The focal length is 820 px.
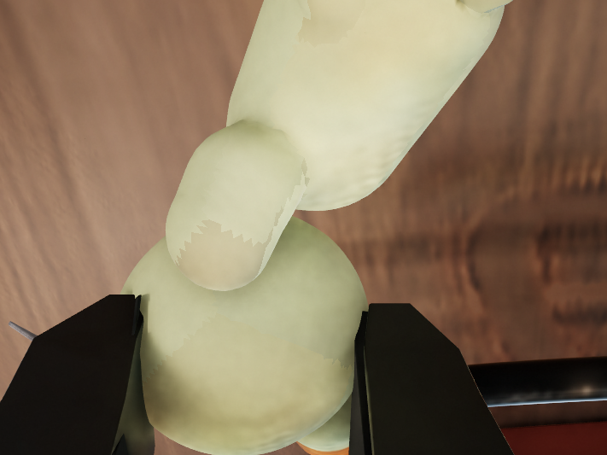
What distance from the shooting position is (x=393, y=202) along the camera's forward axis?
17.5 cm

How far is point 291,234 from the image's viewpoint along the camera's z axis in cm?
9.8

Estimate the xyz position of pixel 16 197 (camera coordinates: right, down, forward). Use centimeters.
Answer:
(-6.1, -0.6, 17.3)

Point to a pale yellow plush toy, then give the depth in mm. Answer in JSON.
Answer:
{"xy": [380, 59], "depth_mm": 73}

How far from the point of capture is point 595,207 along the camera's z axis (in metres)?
0.176

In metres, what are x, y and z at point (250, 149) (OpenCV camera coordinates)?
(-0.005, -0.007, 0.077)

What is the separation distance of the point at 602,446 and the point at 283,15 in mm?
178

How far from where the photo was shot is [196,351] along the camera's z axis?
3.62 inches

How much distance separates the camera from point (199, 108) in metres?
0.159

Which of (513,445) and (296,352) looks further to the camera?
(513,445)

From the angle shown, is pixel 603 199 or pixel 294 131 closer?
pixel 294 131

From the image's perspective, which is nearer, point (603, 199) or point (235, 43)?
point (235, 43)

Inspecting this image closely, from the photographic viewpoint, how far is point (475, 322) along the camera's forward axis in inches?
7.83

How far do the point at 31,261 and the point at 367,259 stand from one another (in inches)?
3.00

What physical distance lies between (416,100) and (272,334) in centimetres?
3.1

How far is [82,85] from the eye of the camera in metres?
0.156

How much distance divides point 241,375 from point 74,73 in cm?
8.5

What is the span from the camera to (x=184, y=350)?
9.3cm
